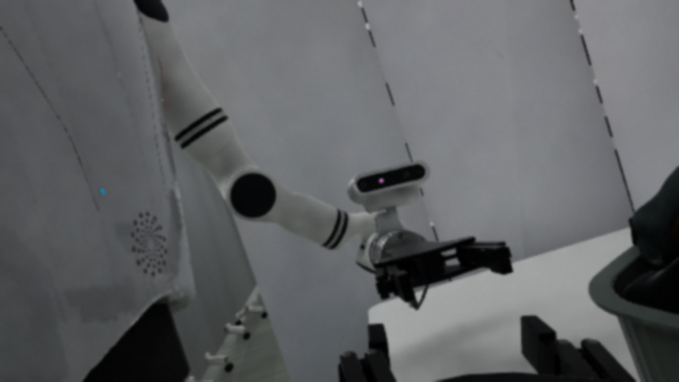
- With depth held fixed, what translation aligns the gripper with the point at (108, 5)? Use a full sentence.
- Relative to where the gripper currently aims, the point at (108, 5) lies 0.219 metres to the left and 0.191 metres up.
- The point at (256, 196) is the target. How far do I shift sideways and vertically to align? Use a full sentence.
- Before approaching the point at (256, 196), the arm must first move 0.165 metres to the left and 0.035 metres up.
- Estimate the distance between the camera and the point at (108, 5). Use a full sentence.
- In camera coordinates, the point at (108, 5) has a depth of 0.283 metres.
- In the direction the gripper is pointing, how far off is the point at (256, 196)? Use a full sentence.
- In the gripper's forward direction, the gap from the tips to the point at (256, 196) measures 0.313 metres.
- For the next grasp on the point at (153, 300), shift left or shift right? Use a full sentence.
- Relative to my fingers, the point at (153, 300) is on my left.
